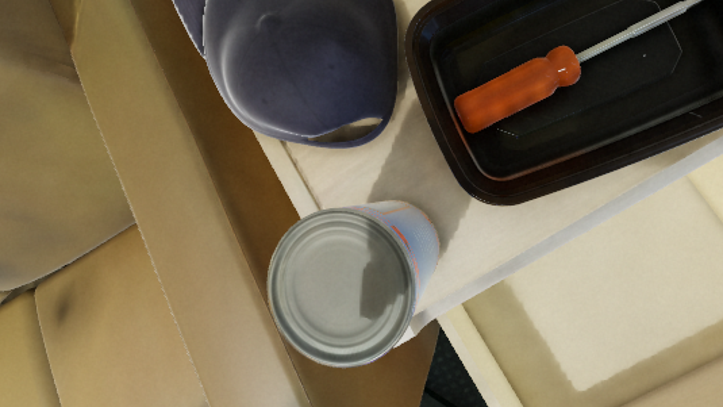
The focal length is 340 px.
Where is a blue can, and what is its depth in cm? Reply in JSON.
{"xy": [352, 272], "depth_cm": 16.5}
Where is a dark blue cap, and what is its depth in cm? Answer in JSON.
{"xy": [316, 30], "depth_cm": 21.7}
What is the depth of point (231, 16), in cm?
25.9
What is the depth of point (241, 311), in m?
0.335
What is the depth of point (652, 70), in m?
0.245
